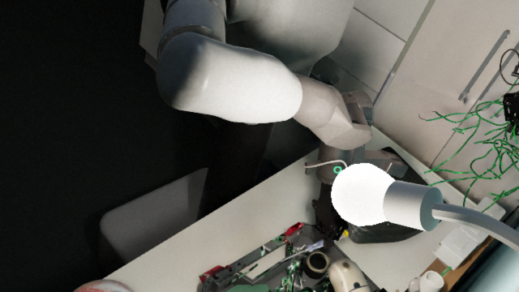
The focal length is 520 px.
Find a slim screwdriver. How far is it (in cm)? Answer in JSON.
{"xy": [316, 245], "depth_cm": 95.8}
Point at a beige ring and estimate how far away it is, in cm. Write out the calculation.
Position in the image: (319, 273)
Edge pixels: (310, 275), (322, 252)
Apparent size = √((322 − 310)² + (275 − 252)²) = 26 px
Real size ≈ 5.4 cm
Distance = focal length × real size ÷ apparent size = 520 × 5.4 ÷ 26 = 108.0 cm
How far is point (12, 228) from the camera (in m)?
1.786
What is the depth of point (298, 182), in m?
1.215
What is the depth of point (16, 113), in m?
2.173
